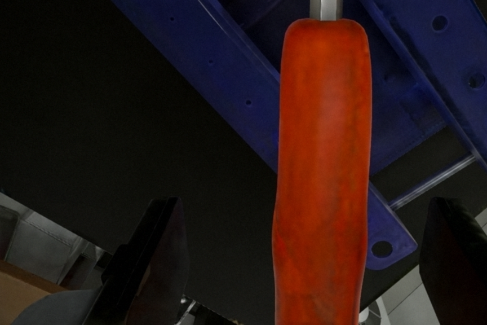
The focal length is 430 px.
Should the end effector go left or right so it's aligned with the spot at pixel x=482, y=209?
A) left
B) right
Answer:
B
The spot at pixel x=3, y=12: left or right of the hand?
A) left
B) right
Answer:
A
Would the hand remain short of the spot at pixel x=482, y=209 following a 10 in forward move along its axis?
A) No
B) Yes
Answer:
A
Give me the range from the camera to the spot at pixel x=3, y=12.
A) 8.8 in
B) 17.0 in
Answer:
A
